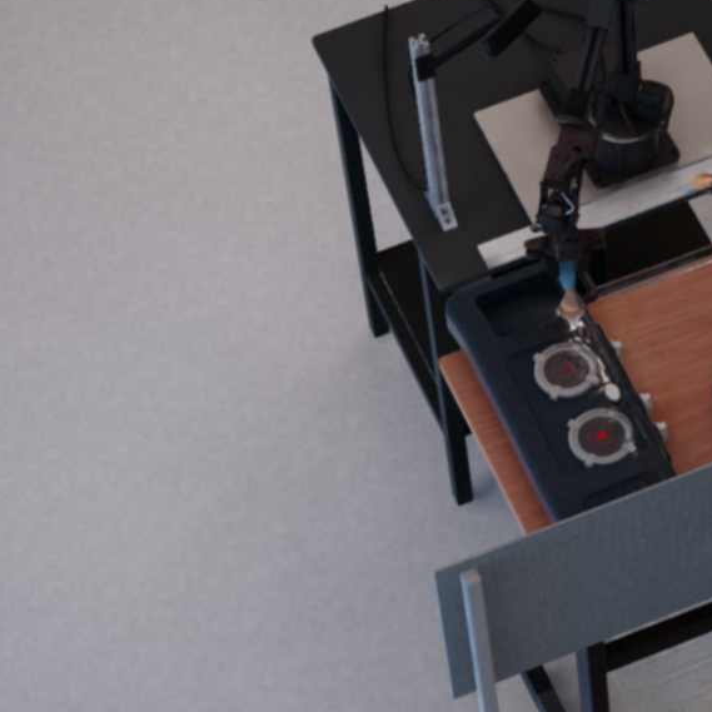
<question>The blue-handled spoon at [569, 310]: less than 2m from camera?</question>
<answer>No</answer>
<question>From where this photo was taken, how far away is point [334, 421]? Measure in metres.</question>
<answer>5.25</answer>
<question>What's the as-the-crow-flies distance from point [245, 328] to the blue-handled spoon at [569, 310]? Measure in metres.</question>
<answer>1.08</answer>
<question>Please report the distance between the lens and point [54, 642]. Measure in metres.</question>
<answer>5.08</answer>
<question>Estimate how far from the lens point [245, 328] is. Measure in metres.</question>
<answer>5.37</answer>
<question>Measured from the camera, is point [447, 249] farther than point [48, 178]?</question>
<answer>No</answer>
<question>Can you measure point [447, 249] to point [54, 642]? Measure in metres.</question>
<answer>0.93</answer>
